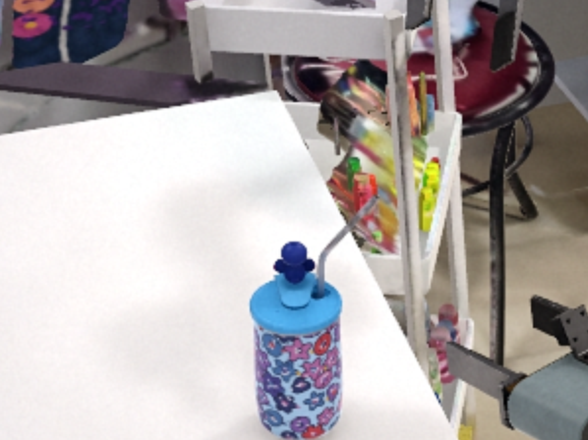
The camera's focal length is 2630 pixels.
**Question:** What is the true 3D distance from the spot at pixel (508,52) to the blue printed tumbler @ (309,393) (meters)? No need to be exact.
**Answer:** 0.4 m

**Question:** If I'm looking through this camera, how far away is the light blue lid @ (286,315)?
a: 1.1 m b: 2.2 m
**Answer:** b

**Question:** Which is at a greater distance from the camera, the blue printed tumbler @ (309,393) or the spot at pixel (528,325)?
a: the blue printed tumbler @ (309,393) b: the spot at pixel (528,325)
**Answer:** b

